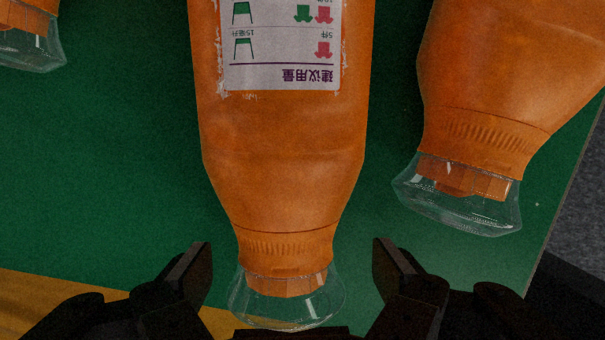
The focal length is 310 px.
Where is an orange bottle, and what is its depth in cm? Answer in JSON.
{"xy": [252, 65], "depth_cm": 12.3}
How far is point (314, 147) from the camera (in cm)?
12.2
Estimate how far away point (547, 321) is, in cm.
8.4
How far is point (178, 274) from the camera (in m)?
0.11
